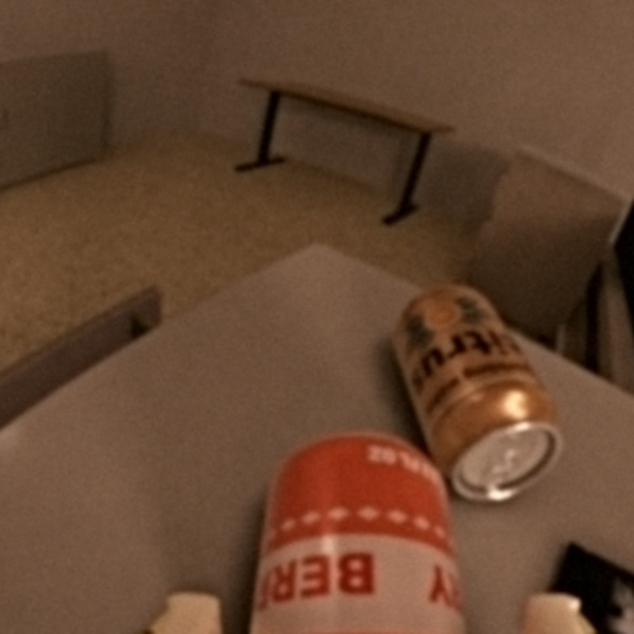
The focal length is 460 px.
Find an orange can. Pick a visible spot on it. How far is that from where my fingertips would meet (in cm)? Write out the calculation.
Where the fingertips would meet: at (372, 616), depth ≈ 13.6 cm
Orange can: at (472, 408), depth ≈ 19.3 cm
Ahead = object depth − fingertip depth = 19.3 − 13.6 = 5.7 cm
Right of the fingertips ≈ 4.3 cm
Down from the fingertips ≈ -6.5 cm
Straight-line distance = √(ahead² + right² + down²) = √(5.7² + 4.3² + (-6.5)²) = 9.7 cm
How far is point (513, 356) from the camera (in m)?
0.214
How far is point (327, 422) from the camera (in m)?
0.238
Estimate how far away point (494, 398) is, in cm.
19.1
